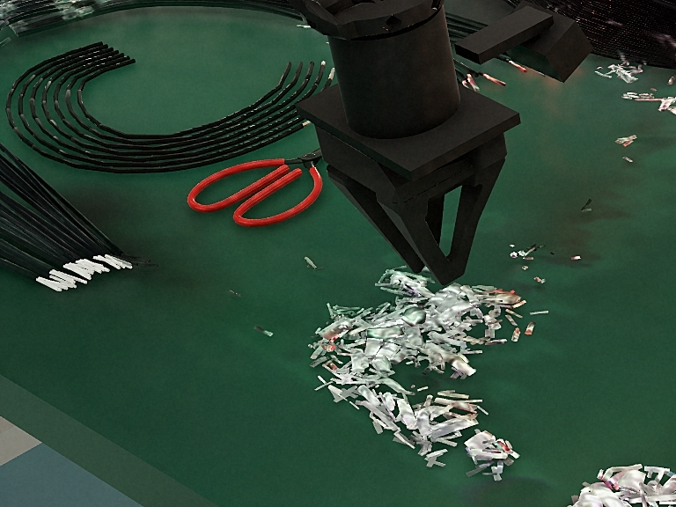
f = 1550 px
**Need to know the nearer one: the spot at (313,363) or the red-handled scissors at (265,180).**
The spot at (313,363)

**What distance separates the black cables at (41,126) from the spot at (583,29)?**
395 mm

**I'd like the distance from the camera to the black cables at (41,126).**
1075 mm

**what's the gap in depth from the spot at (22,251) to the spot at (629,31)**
187 mm

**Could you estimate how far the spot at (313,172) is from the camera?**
981 mm

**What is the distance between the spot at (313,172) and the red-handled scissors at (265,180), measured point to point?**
31 mm

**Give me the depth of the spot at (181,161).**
1013 mm

